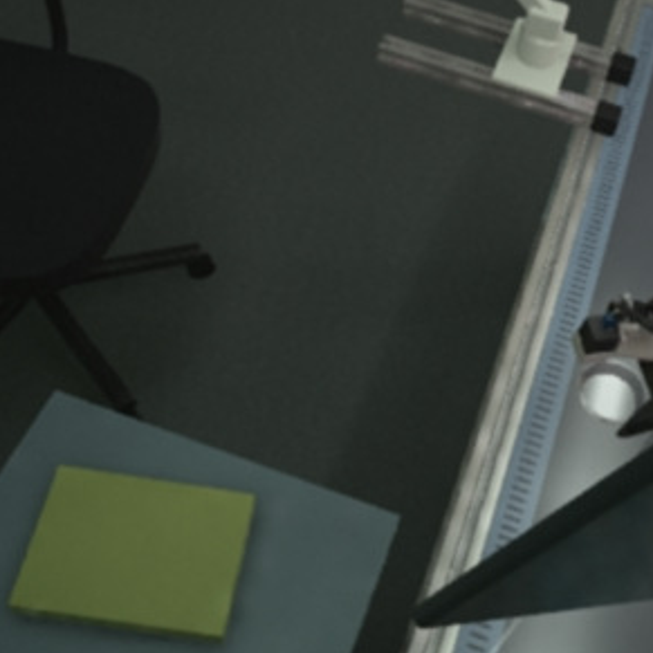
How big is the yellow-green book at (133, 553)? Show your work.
Real size ≈ 21.1 cm
Edges: (31, 538), (239, 569)
Size in the image = √((239 − 31)² + (569 − 538)²) = 210 px
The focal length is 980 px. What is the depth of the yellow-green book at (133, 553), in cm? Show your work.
Distance = focal length × real size / size in the image = 980 × 21.1 / 210 = 98.5 cm
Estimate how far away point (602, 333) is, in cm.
95.3
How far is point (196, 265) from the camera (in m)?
1.986
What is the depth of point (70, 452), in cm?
108.0
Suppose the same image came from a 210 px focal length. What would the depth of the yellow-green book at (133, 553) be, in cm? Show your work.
Distance = focal length × real size / size in the image = 210 × 21.1 / 210 = 21.1 cm
